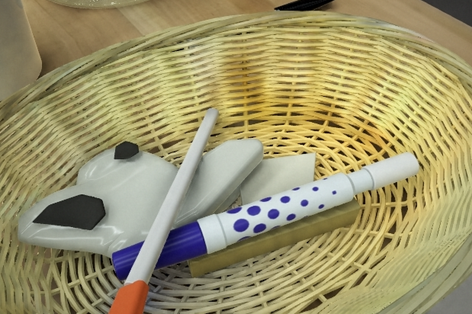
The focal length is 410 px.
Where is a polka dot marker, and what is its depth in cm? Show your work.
Pixel: (284, 203)
Edge pixels: (305, 184), (315, 214)
Apparent size = sqrt((315 - 305)^2 + (214 - 184)^2) = 32 px
True size ≈ 1.4 cm
Distance = focal length * true size / apparent size = 410 * 1.4 / 32 = 17.9 cm
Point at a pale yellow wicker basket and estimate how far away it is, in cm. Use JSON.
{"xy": [413, 273], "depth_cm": 15.5}
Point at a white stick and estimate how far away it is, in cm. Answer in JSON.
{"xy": [150, 248], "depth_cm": 14.9}
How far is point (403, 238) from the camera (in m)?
0.191
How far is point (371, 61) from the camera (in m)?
0.222
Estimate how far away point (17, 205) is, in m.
0.189
